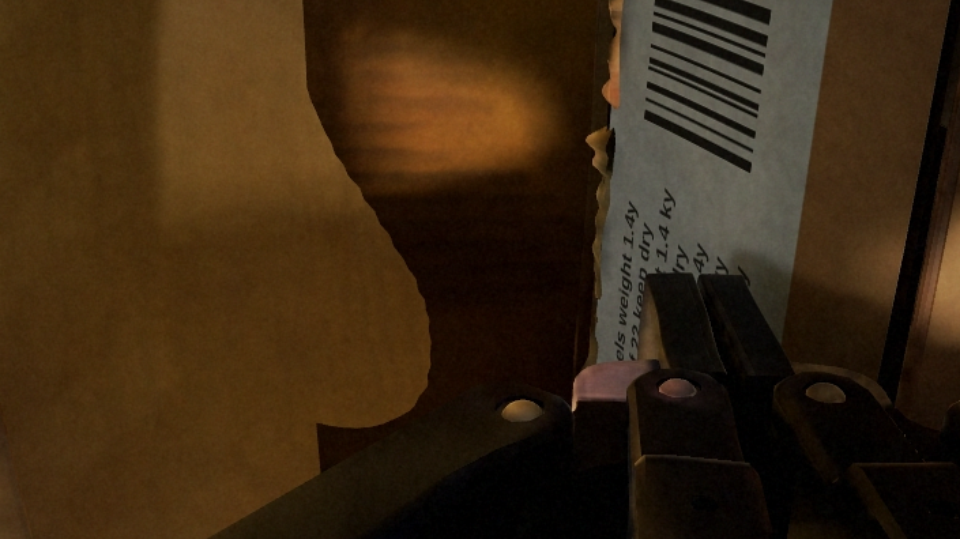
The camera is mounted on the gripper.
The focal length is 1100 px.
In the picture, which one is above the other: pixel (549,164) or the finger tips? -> Pixel (549,164) appears above the finger tips in the picture.
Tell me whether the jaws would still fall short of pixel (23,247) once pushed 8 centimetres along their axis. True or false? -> True
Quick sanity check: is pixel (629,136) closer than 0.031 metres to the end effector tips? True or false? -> False
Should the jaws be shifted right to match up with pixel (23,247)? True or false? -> False
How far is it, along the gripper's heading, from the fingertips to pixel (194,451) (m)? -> 0.112 metres.
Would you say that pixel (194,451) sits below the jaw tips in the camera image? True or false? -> True.
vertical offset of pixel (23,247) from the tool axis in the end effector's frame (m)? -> The gripper's vertical error to pixel (23,247), expressed in its own frame, is 0.023 metres down.
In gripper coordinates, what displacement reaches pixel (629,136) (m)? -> You'd move 0.006 metres left, 0.020 metres up and 0.045 metres forward.
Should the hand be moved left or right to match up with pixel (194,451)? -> From what I can see, left.
